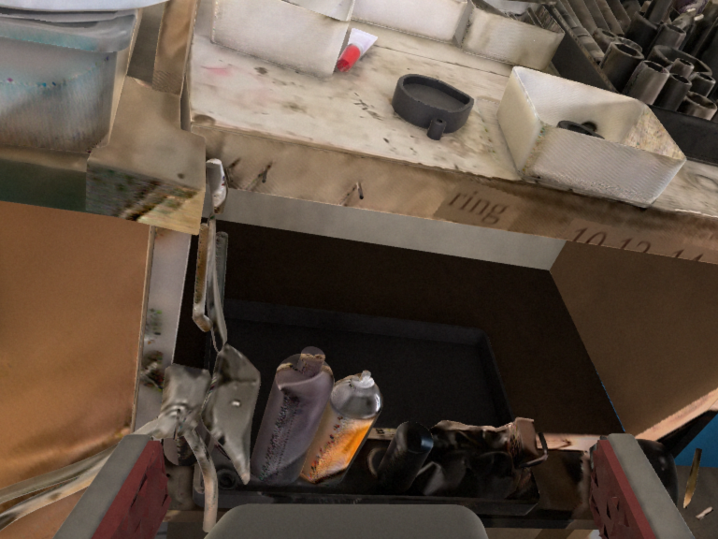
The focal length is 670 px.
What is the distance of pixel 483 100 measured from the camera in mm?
521

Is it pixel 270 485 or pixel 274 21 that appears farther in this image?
pixel 270 485

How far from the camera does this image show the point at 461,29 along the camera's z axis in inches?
23.41

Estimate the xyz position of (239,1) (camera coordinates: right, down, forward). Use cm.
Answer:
(-7.7, -17.4, 44.0)

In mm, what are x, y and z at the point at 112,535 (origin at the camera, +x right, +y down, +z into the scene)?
(-41, 45, 115)

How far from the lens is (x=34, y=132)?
333 millimetres

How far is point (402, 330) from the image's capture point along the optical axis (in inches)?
35.03

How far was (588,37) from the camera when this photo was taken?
0.61 m

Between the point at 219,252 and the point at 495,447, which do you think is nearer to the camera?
the point at 219,252

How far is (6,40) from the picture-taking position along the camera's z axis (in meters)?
0.30

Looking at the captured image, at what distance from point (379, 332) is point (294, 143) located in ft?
1.71

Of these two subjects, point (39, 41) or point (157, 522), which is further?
point (39, 41)

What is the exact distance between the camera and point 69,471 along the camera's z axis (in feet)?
1.61

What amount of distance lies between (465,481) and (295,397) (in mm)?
230

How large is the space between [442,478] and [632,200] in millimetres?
378

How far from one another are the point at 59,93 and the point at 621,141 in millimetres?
400

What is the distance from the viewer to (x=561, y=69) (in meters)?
0.61
